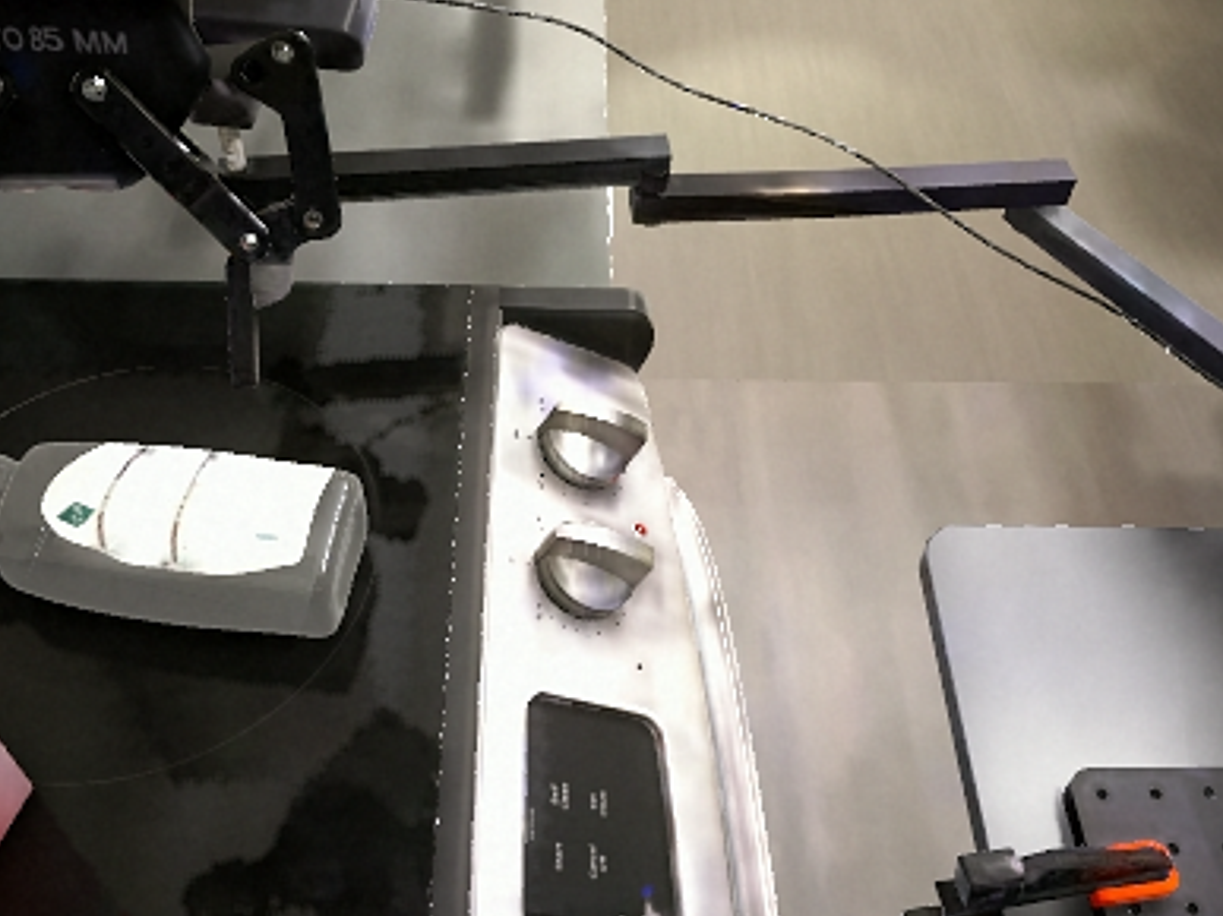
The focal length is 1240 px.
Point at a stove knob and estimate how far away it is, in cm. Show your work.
Pixel: (570, 560)
Endpoints: (540, 544), (633, 590)
Size in pixels = sqrt((633 - 540)^2 + (590 - 544)^2) = 104 px
True size ≈ 5.3 cm
Depth = focal length * true size / size in pixels = 1240 * 5.3 / 104 = 63.2 cm
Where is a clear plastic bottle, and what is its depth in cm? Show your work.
Pixel: (64, 503)
Endpoints: (118, 615), (137, 445)
Size in pixels = sqrt((137 - 118)^2 + (615 - 445)^2) = 171 px
True size ≈ 7.6 cm
Depth = focal length * true size / size in pixels = 1240 * 7.6 / 171 = 55.1 cm
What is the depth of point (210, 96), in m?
0.595
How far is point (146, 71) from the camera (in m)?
0.344
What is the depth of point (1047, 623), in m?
0.643
